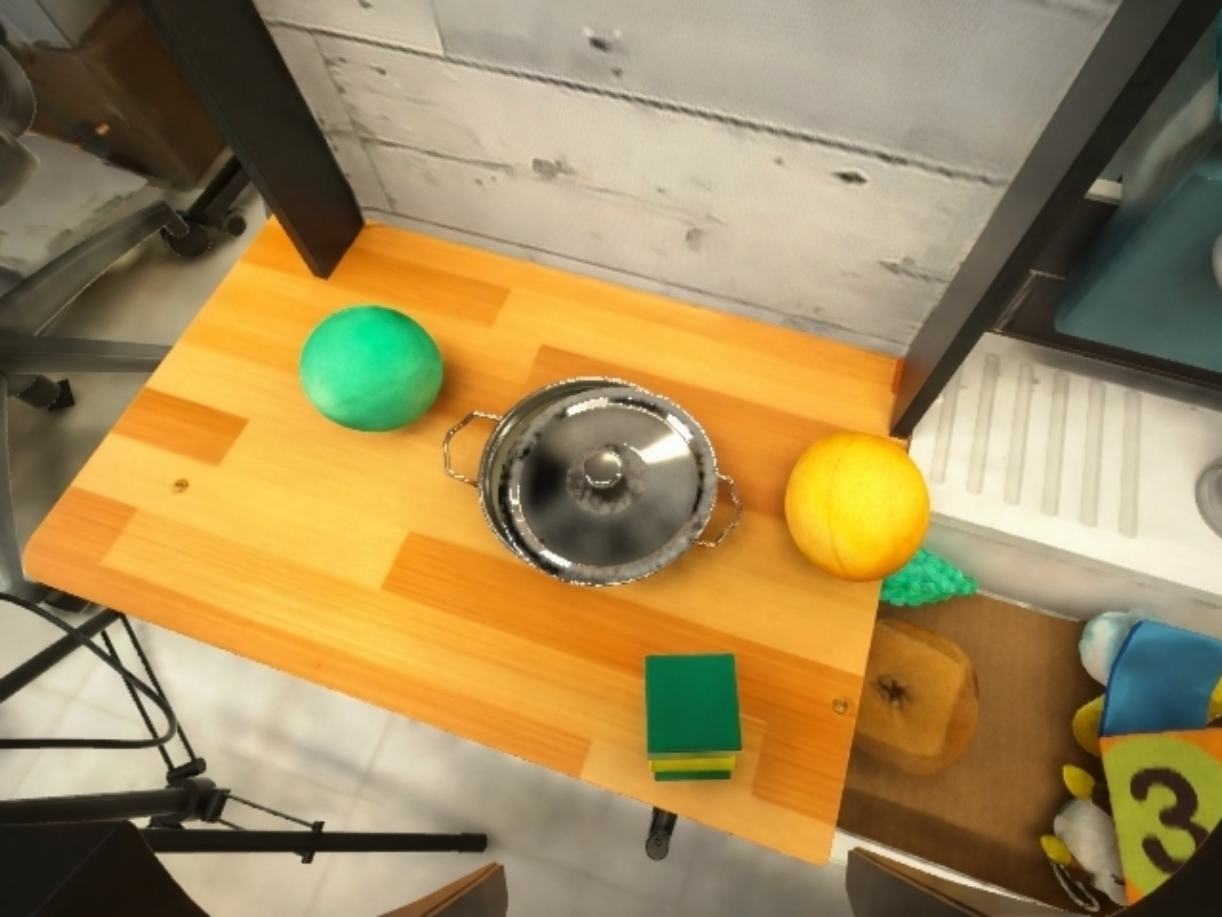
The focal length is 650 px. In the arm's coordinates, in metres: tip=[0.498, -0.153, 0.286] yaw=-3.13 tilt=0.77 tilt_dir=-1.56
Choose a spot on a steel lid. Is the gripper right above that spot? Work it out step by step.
Steel lid: at (592, 484)
Spot straight below the gripper: (667, 798)
Offset right in the picture ≈ -0.027 m
Offset up in the picture ≈ 0.130 m
Picture right, in the arm's axes = (cos(yaw), sin(yaw)) = (cos(-3.13), sin(-3.13)) = (-1.000, -0.012)
Picture up, in the arm's axes = (-sin(yaw), cos(yaw)) = (0.012, -1.000)
Move = offset right × picture right + offset up × picture up = -0.027 × (-1.000, -0.012) + 0.130 × (0.012, -1.000) = (0.029, -0.130) m
Target = tip + move = (0.498, -0.153) + (0.029, -0.130) = (0.527, -0.283) m
Length of the move = √(0.029² + (-0.130)²) = 0.133 m
Lined up (within 0.02 m)? 0.133 ≥ 0.02, so no
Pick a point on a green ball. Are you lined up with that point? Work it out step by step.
Green ball: at (356, 358)
Spot straight below the gripper: (667, 798)
Offset right in the picture ≈ -0.131 m
Offset up in the picture ≈ 0.189 m
Picture right, in the arm's axes = (cos(yaw), sin(yaw)) = (cos(-3.13), sin(-3.13)) = (-1.000, -0.012)
Picture up, in the arm's axes = (-sin(yaw), cos(yaw)) = (0.012, -1.000)
Move = offset right × picture right + offset up × picture up = -0.131 × (-1.000, -0.012) + 0.189 × (0.012, -1.000) = (0.133, -0.187) m
Target = tip + move = (0.498, -0.153) + (0.133, -0.187) = (0.631, -0.340) m
Length of the move = √(0.133² + (-0.187)²) = 0.229 m
Lined up (within 0.02 m)? 0.229 ≥ 0.02, so no
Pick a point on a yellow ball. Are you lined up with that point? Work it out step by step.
Yellow ball: at (854, 493)
Spot straight below the gripper: (667, 798)
Offset right in the picture ≈ 0.080 m
Offset up in the picture ≈ 0.117 m
Picture right, in the arm's axes = (cos(yaw), sin(yaw)) = (cos(-3.13), sin(-3.13)) = (-1.000, -0.012)
Picture up, in the arm's axes = (-sin(yaw), cos(yaw)) = (0.012, -1.000)
Move = offset right × picture right + offset up × picture up = 0.080 × (-1.000, -0.012) + 0.117 × (0.012, -1.000) = (-0.079, -0.118) m
Target = tip + move = (0.498, -0.153) + (-0.079, -0.118) = (0.419, -0.271) m
Length of the move = √((-0.079)² + (-0.118)²) = 0.142 m
Lined up (within 0.02 m)? 0.142 ≥ 0.02, so no
